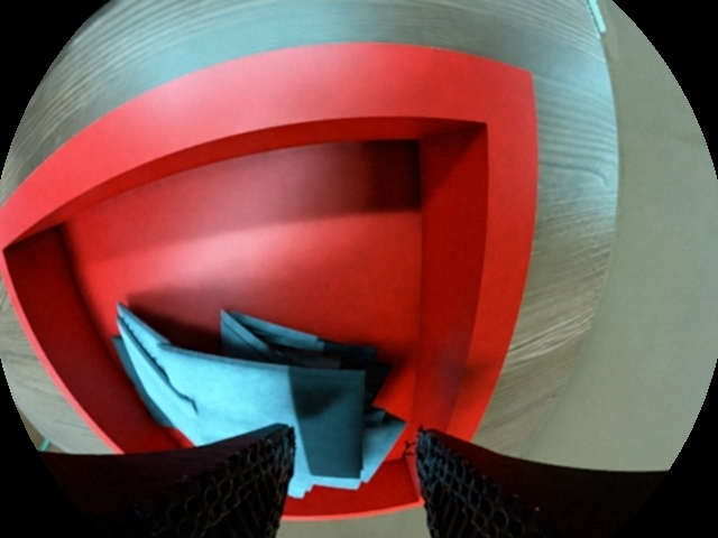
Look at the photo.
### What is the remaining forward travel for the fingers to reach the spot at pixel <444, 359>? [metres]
0.047 m

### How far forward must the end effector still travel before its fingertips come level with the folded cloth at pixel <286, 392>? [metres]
0.010 m

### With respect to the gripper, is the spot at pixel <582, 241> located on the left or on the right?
right

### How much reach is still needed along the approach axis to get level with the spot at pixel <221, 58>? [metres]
0.017 m

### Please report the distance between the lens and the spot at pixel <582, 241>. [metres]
0.157 m

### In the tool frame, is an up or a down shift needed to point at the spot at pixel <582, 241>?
up

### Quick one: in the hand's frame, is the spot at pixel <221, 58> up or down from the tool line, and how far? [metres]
up 0.166 m

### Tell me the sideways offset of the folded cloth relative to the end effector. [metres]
left 0.023 m

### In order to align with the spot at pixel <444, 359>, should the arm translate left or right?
right

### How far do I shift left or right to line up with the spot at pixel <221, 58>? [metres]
left 0.069 m

